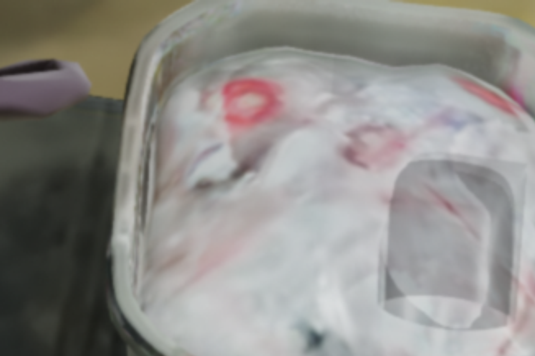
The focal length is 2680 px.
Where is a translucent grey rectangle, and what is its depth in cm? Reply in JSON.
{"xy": [454, 211], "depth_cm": 74.5}
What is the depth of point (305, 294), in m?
0.73
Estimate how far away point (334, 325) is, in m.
0.73
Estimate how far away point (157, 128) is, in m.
0.78
